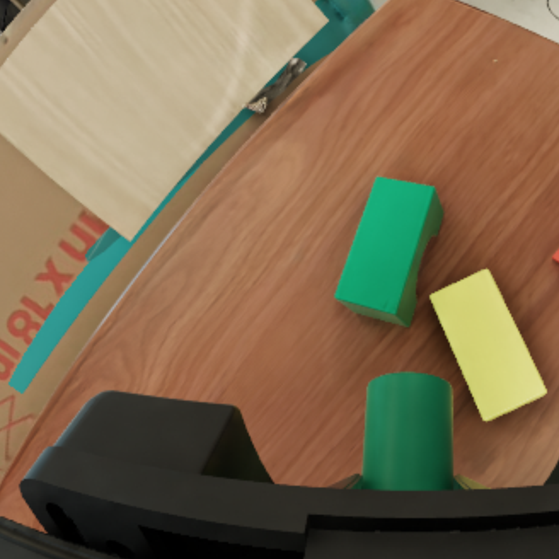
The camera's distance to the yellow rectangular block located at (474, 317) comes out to 19 centimeters.
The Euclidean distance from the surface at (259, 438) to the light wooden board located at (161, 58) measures 25 centimeters.
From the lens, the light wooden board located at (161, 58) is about 31 centimeters away.
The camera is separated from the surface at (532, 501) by 3 centimeters.
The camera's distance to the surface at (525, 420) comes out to 19 centimeters.
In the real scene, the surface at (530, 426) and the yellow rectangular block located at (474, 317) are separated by 5 centimeters, point to point.
